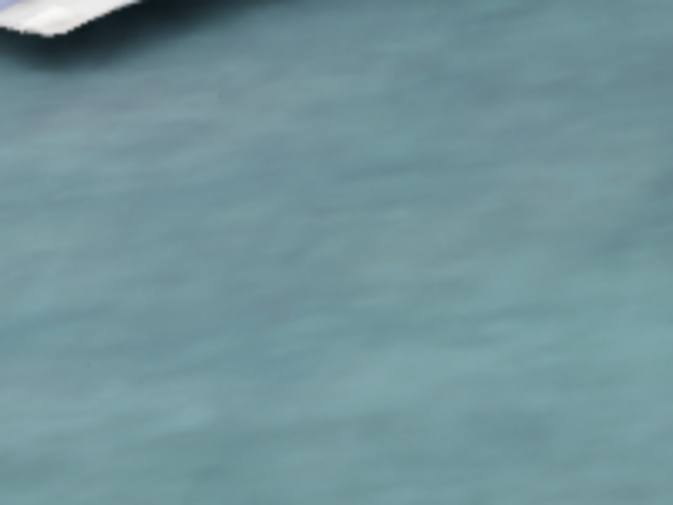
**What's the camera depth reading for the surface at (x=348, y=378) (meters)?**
Around 1.50 m.

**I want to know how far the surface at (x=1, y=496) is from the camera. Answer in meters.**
Around 1.48 m.

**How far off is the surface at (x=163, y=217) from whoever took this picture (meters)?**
Around 1.60 m.

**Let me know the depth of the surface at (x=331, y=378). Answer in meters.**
Around 1.50 m.

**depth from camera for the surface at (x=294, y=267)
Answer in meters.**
Around 1.56 m.

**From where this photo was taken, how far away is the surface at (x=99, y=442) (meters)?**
Around 1.49 m.

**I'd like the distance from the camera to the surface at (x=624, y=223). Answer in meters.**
Around 1.55 m.

